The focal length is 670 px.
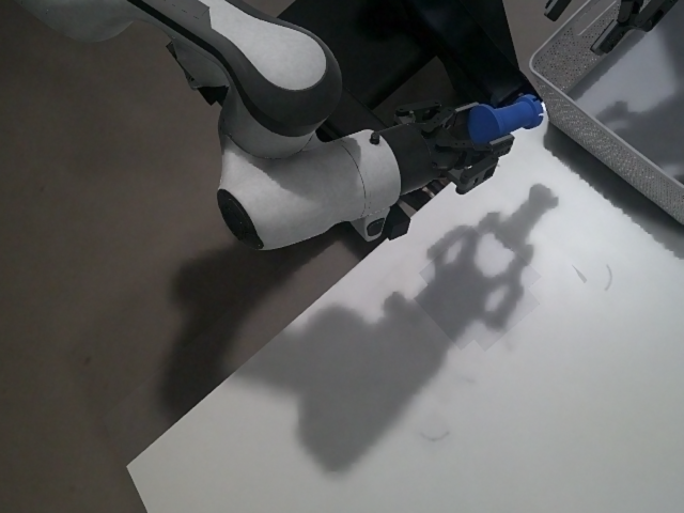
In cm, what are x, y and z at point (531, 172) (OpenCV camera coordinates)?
(26.9, -11.9, 95.0)

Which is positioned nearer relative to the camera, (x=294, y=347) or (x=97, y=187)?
(x=294, y=347)

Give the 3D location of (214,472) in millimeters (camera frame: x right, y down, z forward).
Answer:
(-187, 316, 978)

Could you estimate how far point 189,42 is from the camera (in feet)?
1.990

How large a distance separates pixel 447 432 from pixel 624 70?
1.844 feet

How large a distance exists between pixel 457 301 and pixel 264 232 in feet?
1.227

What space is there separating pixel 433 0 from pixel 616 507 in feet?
3.274

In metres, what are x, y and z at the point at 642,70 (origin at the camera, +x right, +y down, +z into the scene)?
(0.420, -0.260, 0.934)

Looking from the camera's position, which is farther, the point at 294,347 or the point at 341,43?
the point at 341,43

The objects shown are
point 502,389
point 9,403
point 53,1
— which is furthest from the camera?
point 9,403

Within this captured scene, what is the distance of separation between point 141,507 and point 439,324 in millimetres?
1317

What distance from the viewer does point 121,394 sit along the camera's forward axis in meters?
2.022

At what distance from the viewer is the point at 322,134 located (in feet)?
4.933

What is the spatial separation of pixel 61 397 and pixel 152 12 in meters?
1.792

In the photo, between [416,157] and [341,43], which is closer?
[416,157]

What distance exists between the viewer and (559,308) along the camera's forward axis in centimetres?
87.2

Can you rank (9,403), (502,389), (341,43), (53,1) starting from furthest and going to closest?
1. (9,403)
2. (341,43)
3. (502,389)
4. (53,1)

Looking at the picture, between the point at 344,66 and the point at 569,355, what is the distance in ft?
3.074

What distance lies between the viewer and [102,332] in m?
2.132

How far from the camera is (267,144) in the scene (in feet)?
2.142

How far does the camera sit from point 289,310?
190.1 centimetres

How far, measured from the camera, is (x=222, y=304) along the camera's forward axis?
199.5 centimetres

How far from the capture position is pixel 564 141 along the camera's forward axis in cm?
94.7
